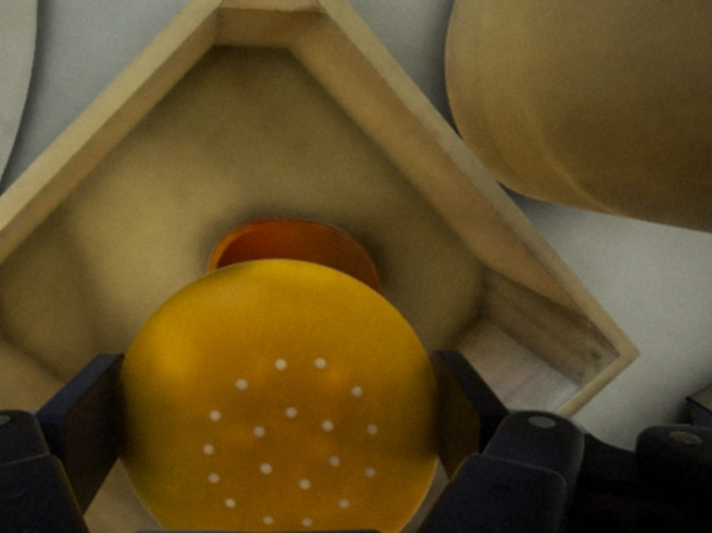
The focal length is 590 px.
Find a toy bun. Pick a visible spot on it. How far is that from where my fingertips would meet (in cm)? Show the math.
Where the fingertips would meet: at (280, 386), depth ≈ 14.4 cm
Toy bun: at (238, 437), depth ≈ 11.6 cm
Forward = object depth - fingertip depth = 11.6 - 14.4 = -2.8 cm
Right of the fingertips ≈ -0.7 cm
Down from the fingertips ≈ 0.5 cm
Straight-line distance = √(forward² + right² + down²) = √((-2.8)² + (-0.7)² + 0.5²) = 2.9 cm
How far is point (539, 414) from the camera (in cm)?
9.3
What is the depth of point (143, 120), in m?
0.170
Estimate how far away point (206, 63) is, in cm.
16.8
